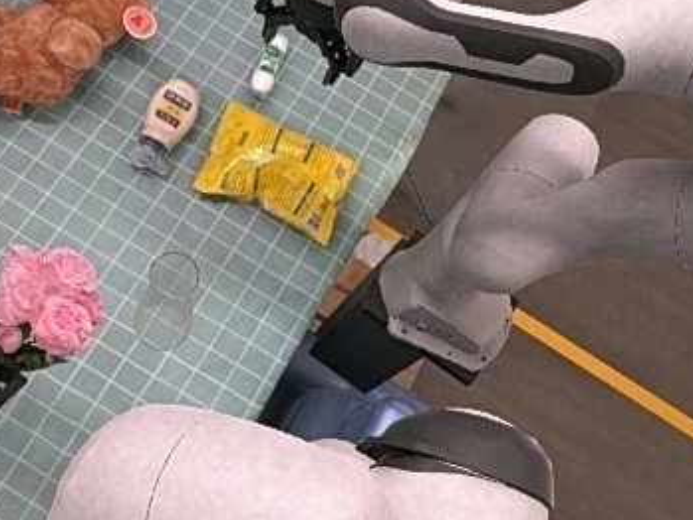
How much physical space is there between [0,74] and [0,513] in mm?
624

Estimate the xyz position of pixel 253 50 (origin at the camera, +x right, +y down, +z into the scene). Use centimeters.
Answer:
(-16.7, -36.7, 138.2)

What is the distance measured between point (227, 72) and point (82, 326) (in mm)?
698

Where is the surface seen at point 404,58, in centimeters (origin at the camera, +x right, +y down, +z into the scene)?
(5.0, -18.5, 74.2)

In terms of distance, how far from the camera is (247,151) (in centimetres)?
126.4

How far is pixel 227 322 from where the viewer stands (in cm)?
119.5

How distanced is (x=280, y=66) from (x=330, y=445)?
0.801 m

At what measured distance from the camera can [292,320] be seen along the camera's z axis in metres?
1.227

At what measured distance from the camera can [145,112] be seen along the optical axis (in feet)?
4.202

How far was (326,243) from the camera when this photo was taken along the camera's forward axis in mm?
1268

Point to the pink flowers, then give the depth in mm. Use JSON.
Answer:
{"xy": [38, 290], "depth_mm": 755}

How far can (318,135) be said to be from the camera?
1.358 m

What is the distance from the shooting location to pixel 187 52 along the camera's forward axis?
4.408ft

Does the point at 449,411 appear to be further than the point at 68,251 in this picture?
No

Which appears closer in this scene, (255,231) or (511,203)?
(511,203)

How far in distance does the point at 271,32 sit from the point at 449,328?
0.510 m

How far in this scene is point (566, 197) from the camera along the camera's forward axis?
0.897 m

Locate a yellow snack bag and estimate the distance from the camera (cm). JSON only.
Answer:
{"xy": [263, 153], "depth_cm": 126.5}

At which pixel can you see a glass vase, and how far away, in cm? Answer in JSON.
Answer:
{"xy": [157, 316], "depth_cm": 101.7}

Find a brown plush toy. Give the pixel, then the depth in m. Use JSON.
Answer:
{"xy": [36, 64], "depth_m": 1.161}

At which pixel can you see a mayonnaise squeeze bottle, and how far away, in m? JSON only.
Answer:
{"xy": [183, 108], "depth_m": 1.259}
